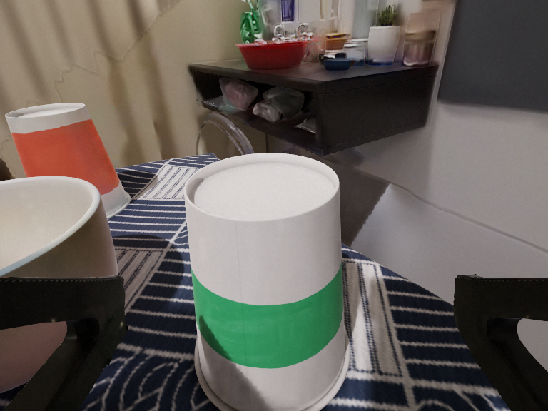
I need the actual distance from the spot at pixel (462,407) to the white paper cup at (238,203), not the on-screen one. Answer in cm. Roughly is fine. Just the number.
12
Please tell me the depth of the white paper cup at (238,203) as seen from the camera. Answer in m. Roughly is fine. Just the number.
0.10
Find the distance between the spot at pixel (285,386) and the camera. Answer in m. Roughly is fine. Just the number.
0.11
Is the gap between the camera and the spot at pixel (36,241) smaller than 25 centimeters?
Yep
